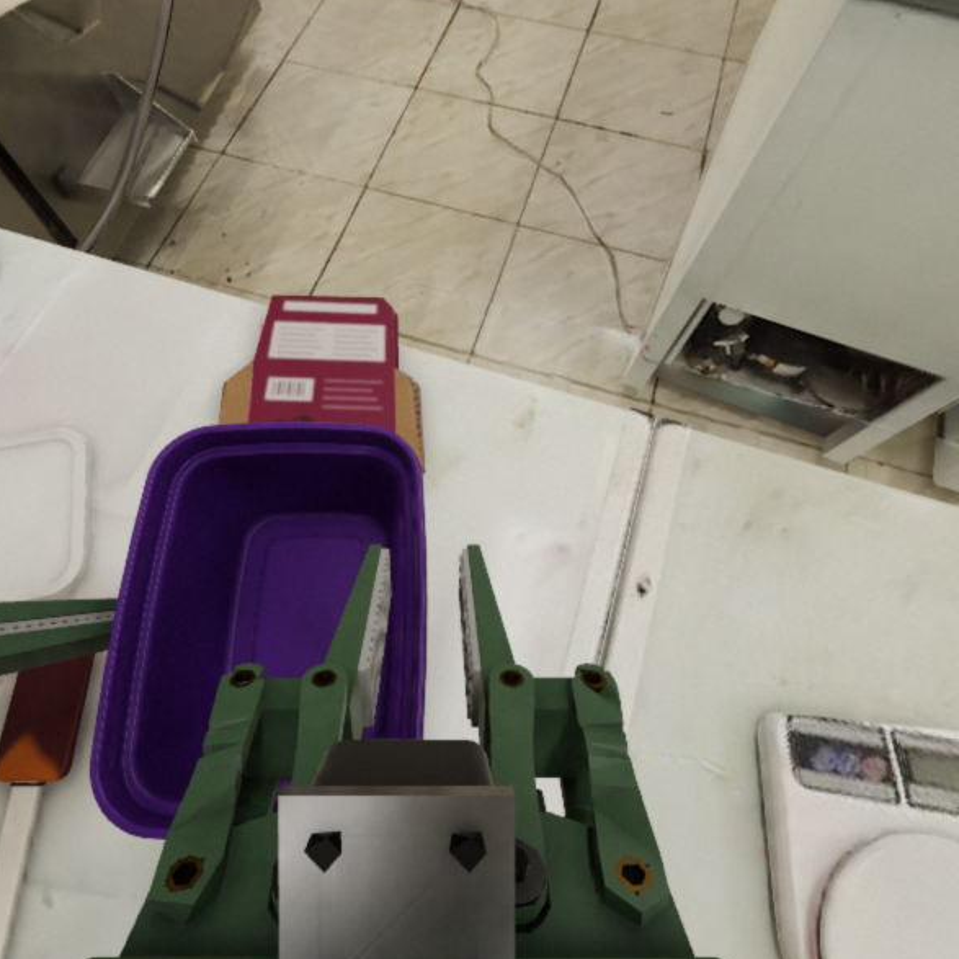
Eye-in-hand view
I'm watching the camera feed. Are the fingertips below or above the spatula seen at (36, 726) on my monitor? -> Above.
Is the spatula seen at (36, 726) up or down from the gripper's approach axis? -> down
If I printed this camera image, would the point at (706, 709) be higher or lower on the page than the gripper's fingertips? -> Lower.
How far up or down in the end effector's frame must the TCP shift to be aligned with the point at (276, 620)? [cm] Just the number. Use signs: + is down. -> 6.2
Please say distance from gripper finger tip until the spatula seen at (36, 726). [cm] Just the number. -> 28.9
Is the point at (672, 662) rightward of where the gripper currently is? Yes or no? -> Yes.
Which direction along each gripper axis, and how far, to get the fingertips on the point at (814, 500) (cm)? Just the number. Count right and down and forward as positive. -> [28.0, 4.6, 17.4]
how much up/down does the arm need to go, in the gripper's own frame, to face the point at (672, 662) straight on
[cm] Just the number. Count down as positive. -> 12.6
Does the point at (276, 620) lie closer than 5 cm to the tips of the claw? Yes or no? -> No.
